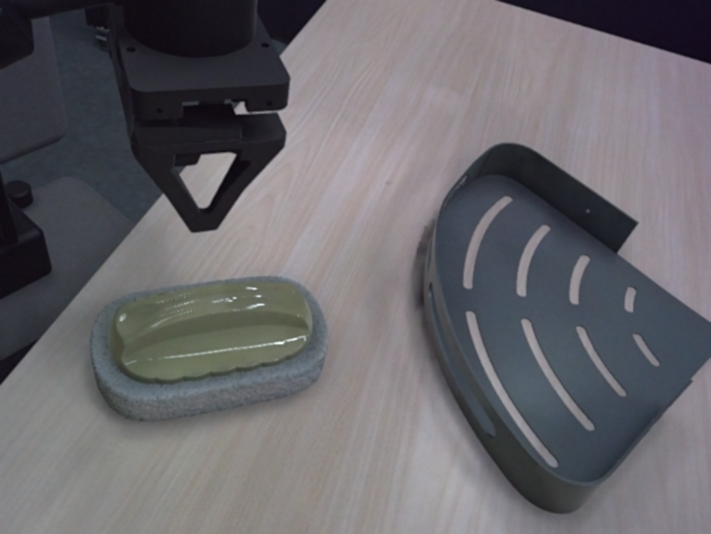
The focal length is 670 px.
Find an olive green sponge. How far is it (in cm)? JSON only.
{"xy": [255, 344], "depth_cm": 37.7}
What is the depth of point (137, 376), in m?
0.35
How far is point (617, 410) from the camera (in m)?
0.42
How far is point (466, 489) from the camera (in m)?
0.37
